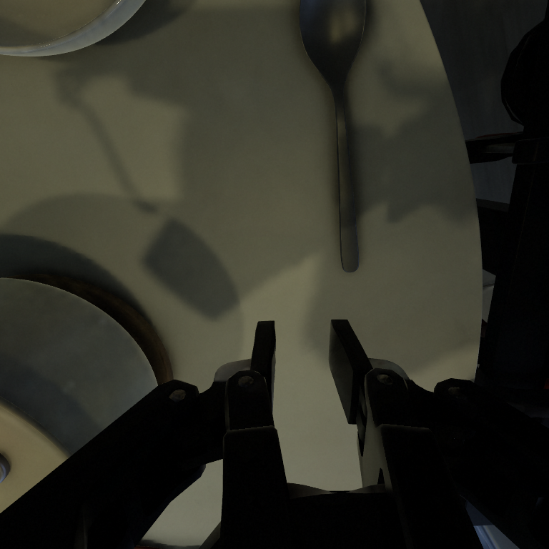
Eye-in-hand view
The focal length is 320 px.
Operator: Give me the range from the camera to the silver spoon seen at (327, 21).
Robot: ~19 cm
Operator: what depth is the spot at pixel (503, 353) at
Robot: ~29 cm
Operator: Does the spot at pixel (384, 36) lie beyond 8 cm of the camera? (Y/N)
Robot: Y
Operator: distance camera the spot at pixel (28, 10)
Robot: ~18 cm
Operator: How much farther off is the spot at pixel (48, 248) than the spot at pixel (389, 6)?
Robot: ~5 cm
Operator: From this vantage point, how far off is the spot at pixel (110, 360)?
Robot: ~20 cm
